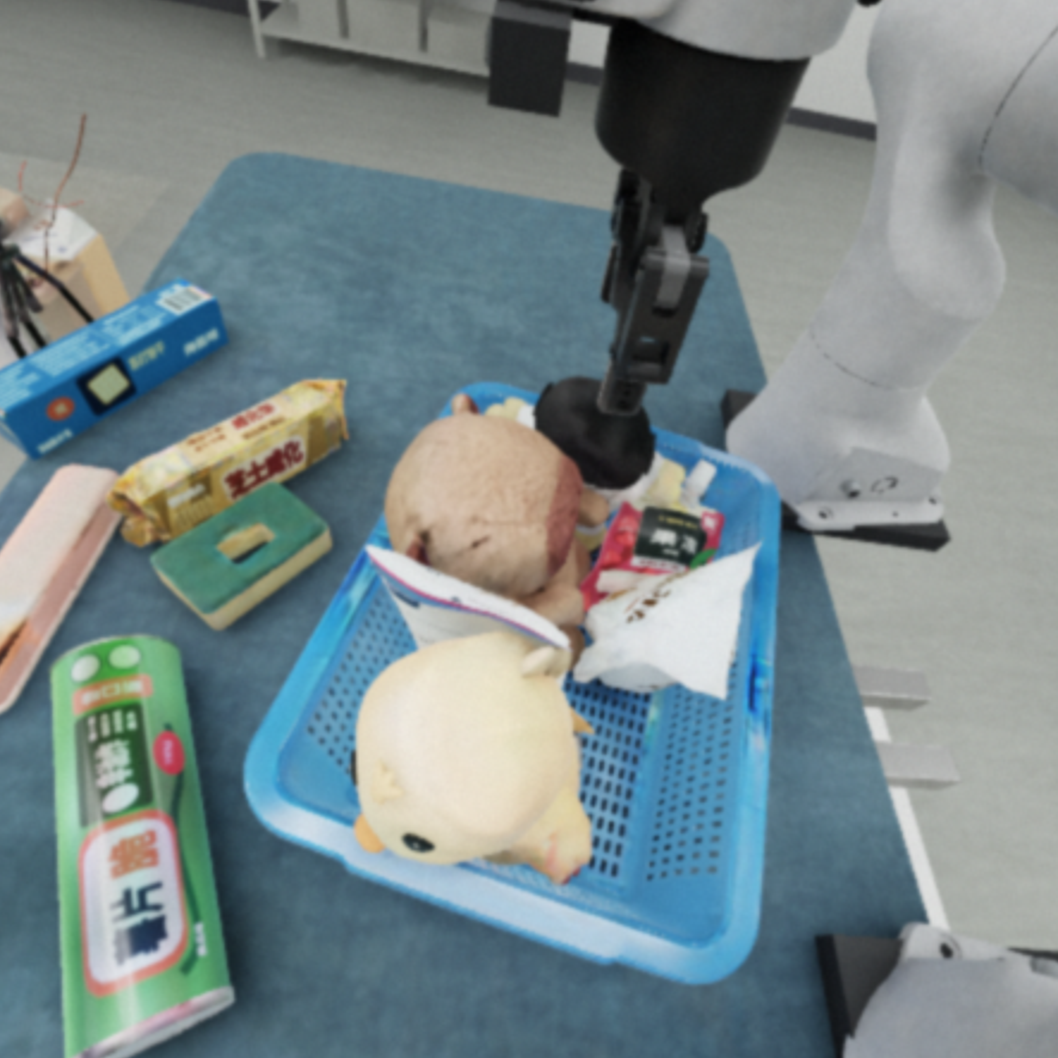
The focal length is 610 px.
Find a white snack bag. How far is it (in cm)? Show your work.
Location: (689, 607)
Endpoints: (604, 598), (737, 626)
Size in pixels = sqrt((737 - 604)**2 + (626 - 598)**2) = 136 px
Real size ~ 9.1 cm
Depth = focal length * real size / size in pixels = 610 * 9.1 / 136 = 40.8 cm
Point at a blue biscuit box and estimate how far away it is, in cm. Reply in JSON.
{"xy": [165, 323], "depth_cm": 54.7}
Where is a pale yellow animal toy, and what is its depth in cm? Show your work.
Location: (462, 777)
Endpoints: (461, 861), (500, 630)
Size in pixels = sqrt((500 - 461)**2 + (861 - 630)**2) = 234 px
Real size ~ 9.4 cm
Depth = focal length * real size / size in pixels = 610 * 9.4 / 234 = 24.5 cm
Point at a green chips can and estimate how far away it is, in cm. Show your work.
Location: (113, 844)
Endpoints: (132, 635), (146, 1019)
Size in pixels = sqrt((146 - 132)**2 + (1019 - 635)**2) = 384 px
Real size ~ 19.4 cm
Depth = focal length * real size / size in pixels = 610 * 19.4 / 384 = 30.8 cm
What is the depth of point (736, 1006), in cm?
36.1
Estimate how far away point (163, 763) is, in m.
0.336
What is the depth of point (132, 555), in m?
0.468
